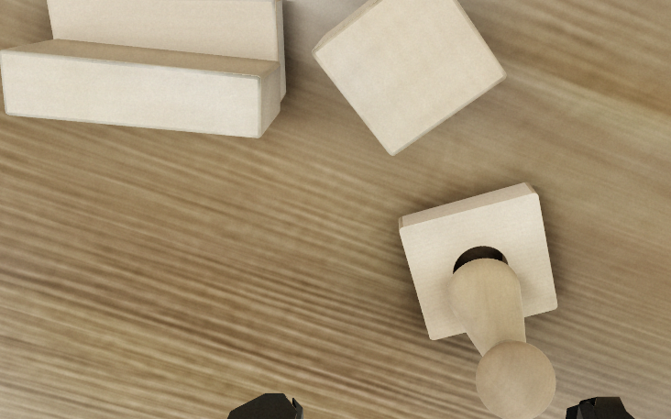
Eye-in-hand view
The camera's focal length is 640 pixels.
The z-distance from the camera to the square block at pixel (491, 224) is 19.9 centimeters.
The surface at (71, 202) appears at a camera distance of 21.4 centimeters.
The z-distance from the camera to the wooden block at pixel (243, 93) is 15.5 centimeters.
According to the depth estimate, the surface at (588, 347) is 22.5 centimeters from the camera.
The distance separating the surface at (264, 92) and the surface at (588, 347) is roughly 15.0 centimeters.
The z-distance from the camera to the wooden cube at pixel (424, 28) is 13.3 centimeters.
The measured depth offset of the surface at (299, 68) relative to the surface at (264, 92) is 3.7 centimeters.
